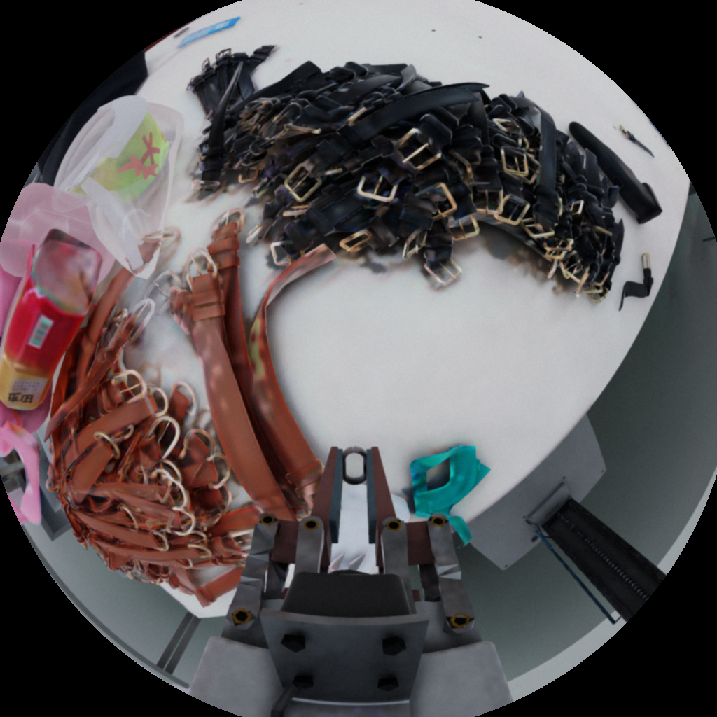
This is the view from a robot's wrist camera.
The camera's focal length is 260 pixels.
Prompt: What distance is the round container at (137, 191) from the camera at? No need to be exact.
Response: Close to 12 cm.

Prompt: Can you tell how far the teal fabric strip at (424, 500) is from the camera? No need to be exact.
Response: Depth: 20 cm.

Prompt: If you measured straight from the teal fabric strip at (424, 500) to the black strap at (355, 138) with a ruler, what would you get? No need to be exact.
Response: Roughly 28 cm.

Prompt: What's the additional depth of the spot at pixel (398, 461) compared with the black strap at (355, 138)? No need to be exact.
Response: 9 cm farther.

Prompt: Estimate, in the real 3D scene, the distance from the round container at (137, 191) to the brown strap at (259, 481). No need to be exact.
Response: I get 25 cm.

